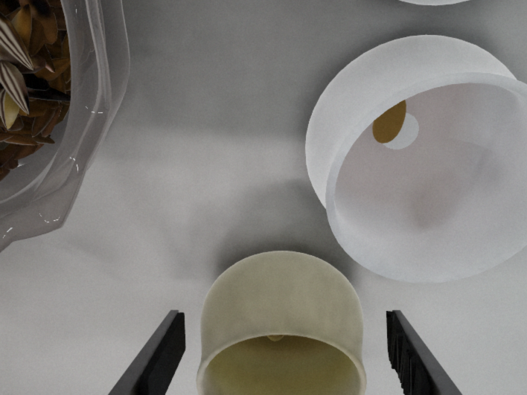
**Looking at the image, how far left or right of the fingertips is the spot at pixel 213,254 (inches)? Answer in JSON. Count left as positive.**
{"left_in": 1.4}

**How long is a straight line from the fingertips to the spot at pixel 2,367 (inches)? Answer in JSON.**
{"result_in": 7.4}

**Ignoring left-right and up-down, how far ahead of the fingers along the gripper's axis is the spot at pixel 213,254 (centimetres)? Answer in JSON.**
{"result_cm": 1.5}

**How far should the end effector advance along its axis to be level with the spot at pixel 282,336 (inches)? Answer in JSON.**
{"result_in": 0.7}

